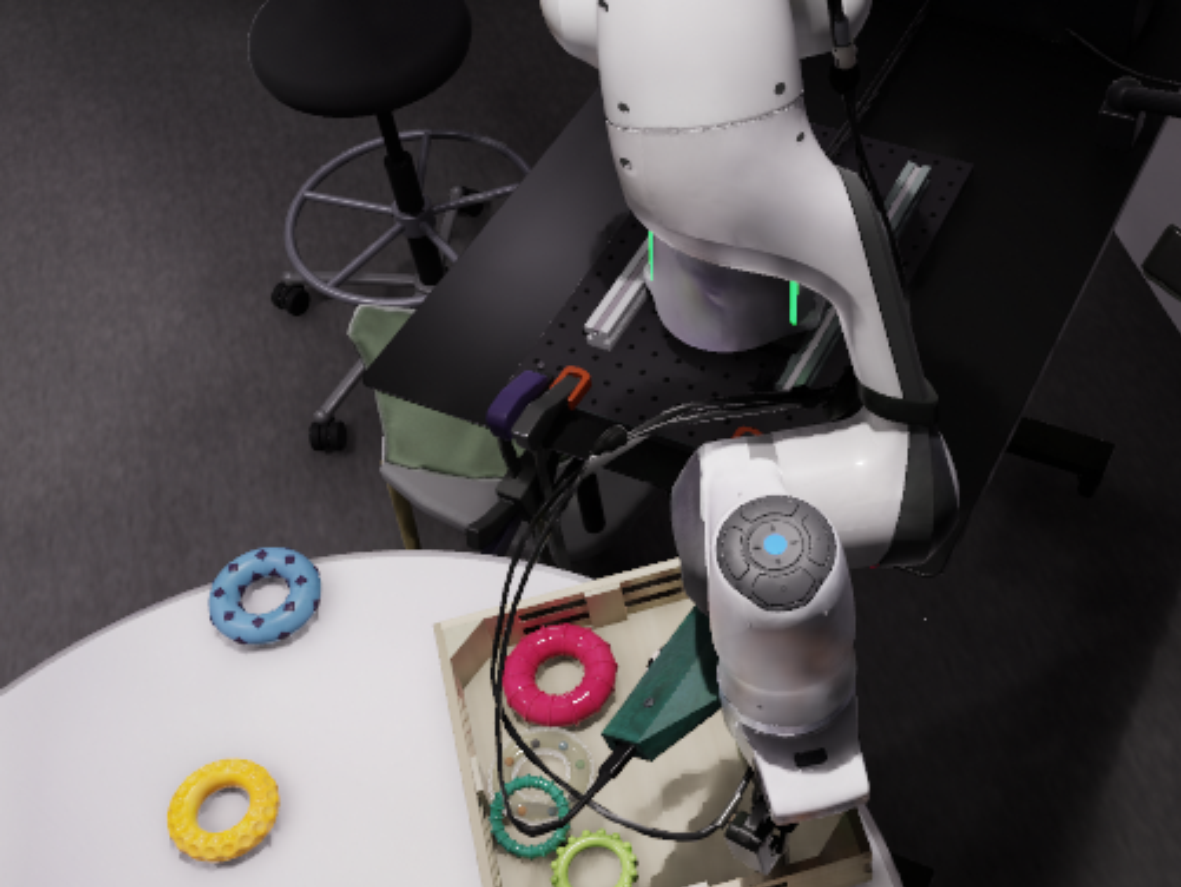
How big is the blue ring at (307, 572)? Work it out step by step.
Real size ≈ 9.3 cm
Edges: (210, 595), (320, 595)
Size in the image = 320 - 210 = 110 px
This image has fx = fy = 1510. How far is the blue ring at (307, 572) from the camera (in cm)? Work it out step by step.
Distance from the camera = focal length * real size / size in the image = 1510 * 9.3 / 110 = 127.7 cm
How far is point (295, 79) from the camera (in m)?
2.32
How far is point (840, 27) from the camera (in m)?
1.05
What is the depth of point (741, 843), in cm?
102.1
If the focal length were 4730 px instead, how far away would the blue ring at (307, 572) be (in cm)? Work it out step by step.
Distance from the camera = focal length * real size / size in the image = 4730 * 9.3 / 110 = 399.9 cm
